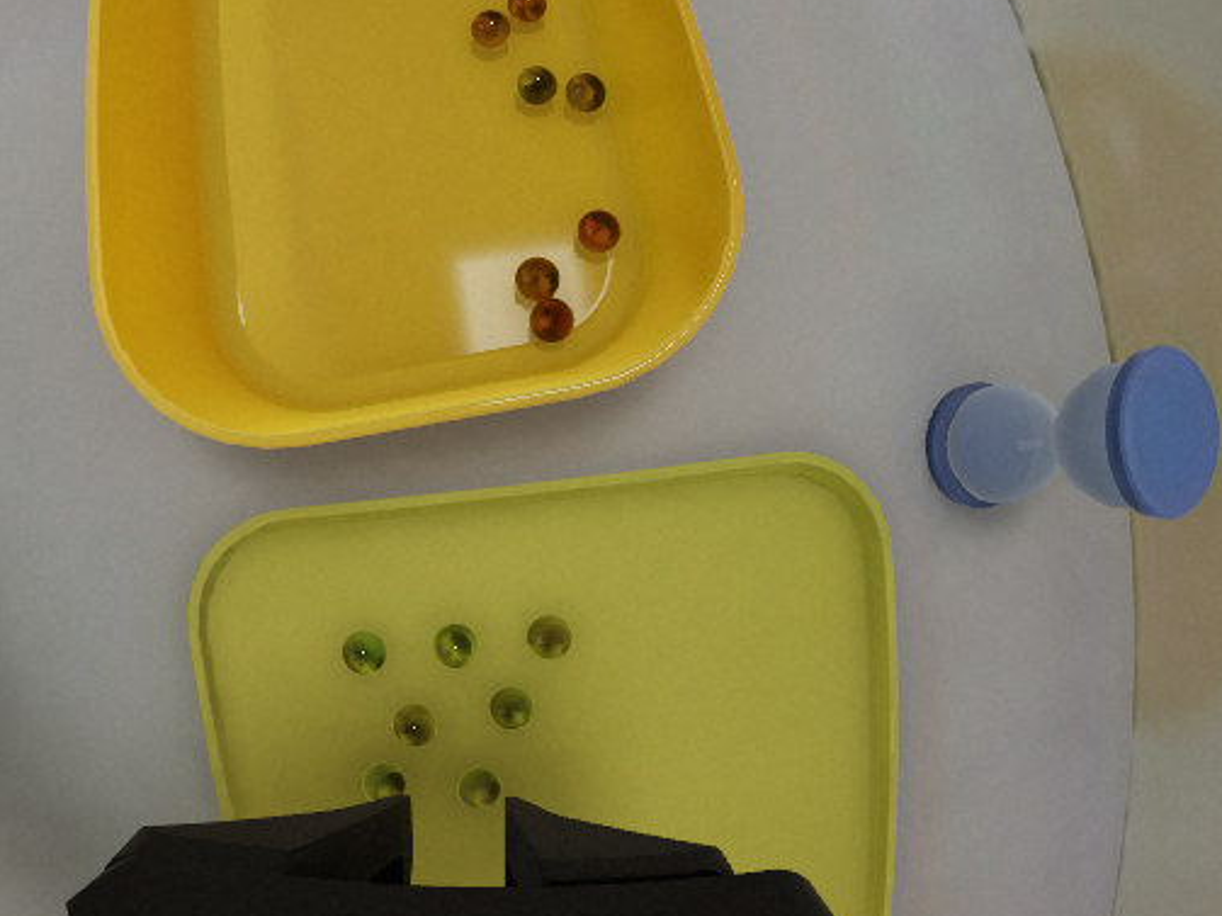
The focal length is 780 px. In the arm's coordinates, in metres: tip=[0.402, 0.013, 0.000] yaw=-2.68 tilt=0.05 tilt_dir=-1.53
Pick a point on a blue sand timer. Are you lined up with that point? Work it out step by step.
Blue sand timer: at (977, 436)
Where the gripper would land: (468, 702)
Error right in the image ≈ 0.152 m
Error up in the image ≈ 0.076 m
Image right, in the arm's axes = (cos(yaw), sin(yaw)) = (cos(-2.68), sin(-2.68)) = (-0.895, -0.445)
Image up, in the arm's axes = (-sin(yaw), cos(yaw)) = (0.445, -0.895)
Move = error right · image right + error up · image up = 0.152 · (-0.895, -0.445) + 0.076 · (0.445, -0.895) = (-0.102, -0.136) m
New position = tip + move = (0.402, 0.013) + (-0.102, -0.136) = (0.300, -0.123) m
Length of the move = √((-0.102)² + (-0.136)²) = 0.170 m
Lined up (within 0.02 m)? 0.170 ≥ 0.02, so no
